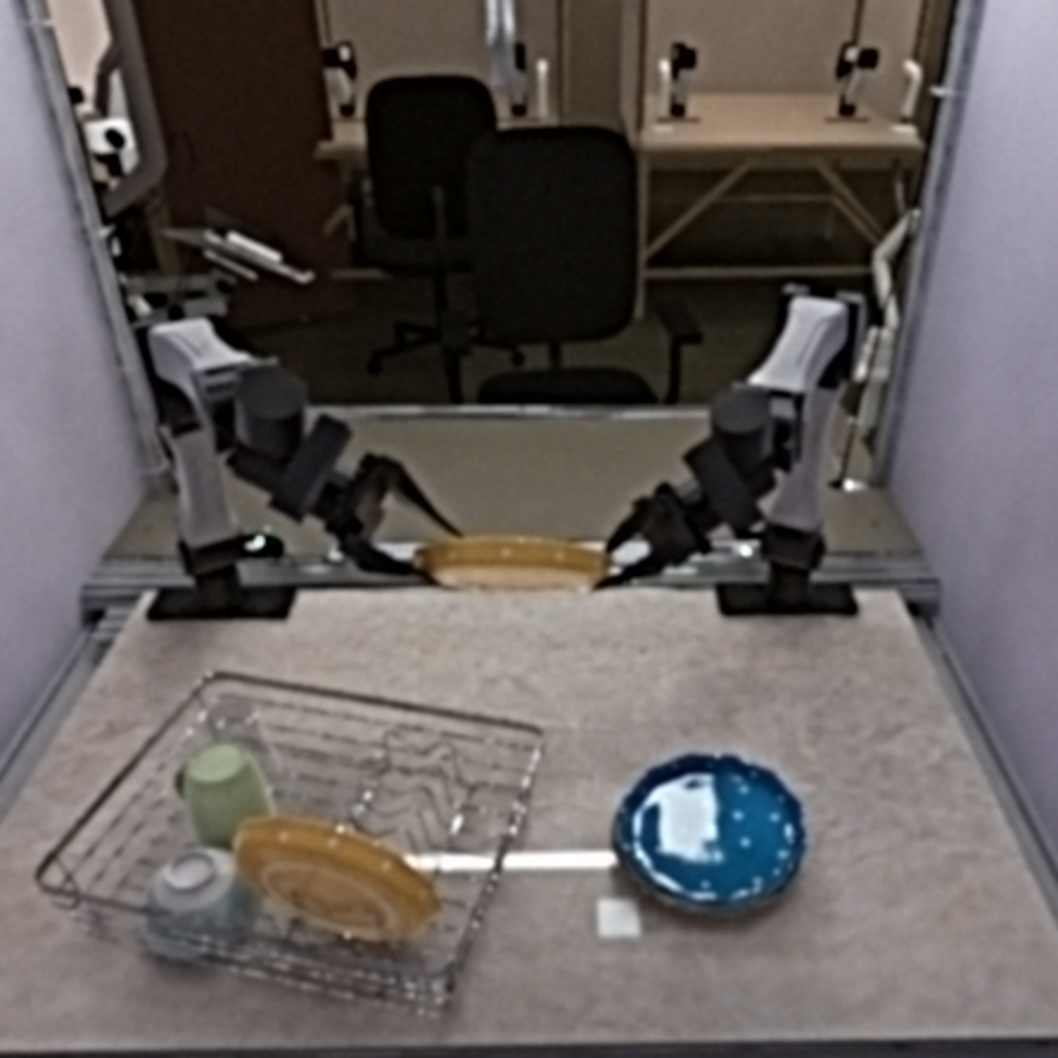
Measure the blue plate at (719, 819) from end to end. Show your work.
True size ≈ 19.2 cm
Edges: (619, 825), (806, 836)
Size in pixels = √((806 - 619)² + (836 - 825)²) = 187 px
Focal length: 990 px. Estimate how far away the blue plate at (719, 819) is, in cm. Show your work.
Depth = focal length × true size / size in pixels = 990 × 19.2 / 187 = 101.6 cm
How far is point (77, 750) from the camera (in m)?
1.178
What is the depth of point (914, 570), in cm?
151.8
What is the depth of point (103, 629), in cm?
139.8
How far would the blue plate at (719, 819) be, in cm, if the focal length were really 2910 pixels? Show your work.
Depth = focal length × true size / size in pixels = 2910 × 19.2 / 187 = 298.8 cm
